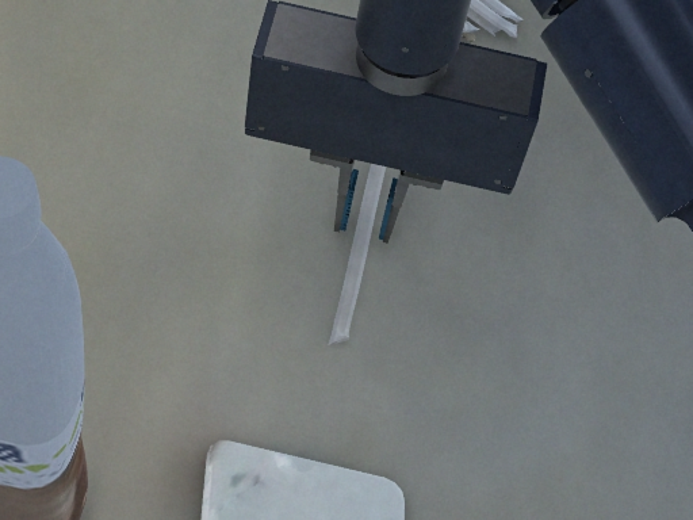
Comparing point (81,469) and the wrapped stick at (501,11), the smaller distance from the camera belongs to point (81,469).
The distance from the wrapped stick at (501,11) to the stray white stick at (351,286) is 0.25 m.
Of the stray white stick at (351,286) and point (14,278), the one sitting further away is the stray white stick at (351,286).
